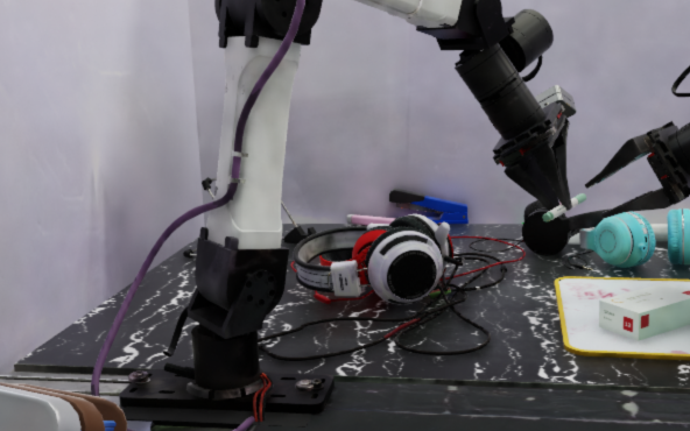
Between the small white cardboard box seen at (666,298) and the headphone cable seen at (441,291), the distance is 0.272 meters.
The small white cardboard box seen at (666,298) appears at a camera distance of 0.908 meters.
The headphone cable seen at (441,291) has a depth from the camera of 1.036 meters.
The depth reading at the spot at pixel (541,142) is 0.890 meters.
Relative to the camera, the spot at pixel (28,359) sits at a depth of 0.903 meters.
